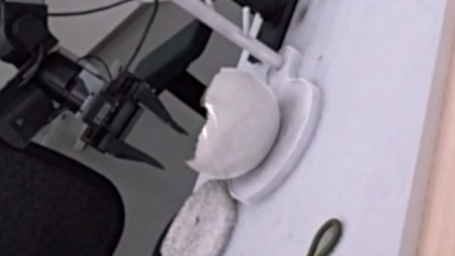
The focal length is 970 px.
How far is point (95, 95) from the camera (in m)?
1.135
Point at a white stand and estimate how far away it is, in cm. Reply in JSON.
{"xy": [298, 111], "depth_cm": 118.3}
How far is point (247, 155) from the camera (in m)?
1.145
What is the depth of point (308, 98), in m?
1.178
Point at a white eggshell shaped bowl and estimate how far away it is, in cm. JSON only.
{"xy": [248, 112], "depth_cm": 114.3}
